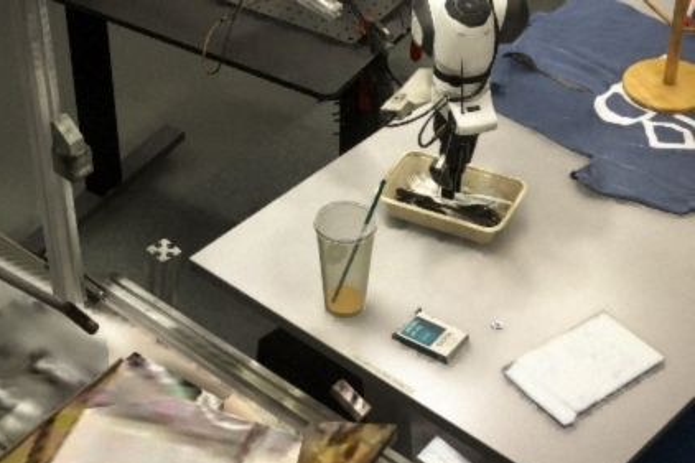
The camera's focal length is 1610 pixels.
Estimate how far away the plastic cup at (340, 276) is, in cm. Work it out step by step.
Physical size ≈ 7.0 cm
Endpoints: (321, 276), (368, 276)
Apparent size = 368 − 321 = 47 px
Depth = focal length × physical size / apparent size = 1610 × 7.0 / 47 = 239.8 cm
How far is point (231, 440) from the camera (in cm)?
213.9
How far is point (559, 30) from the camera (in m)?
3.06
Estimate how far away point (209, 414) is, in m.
2.18
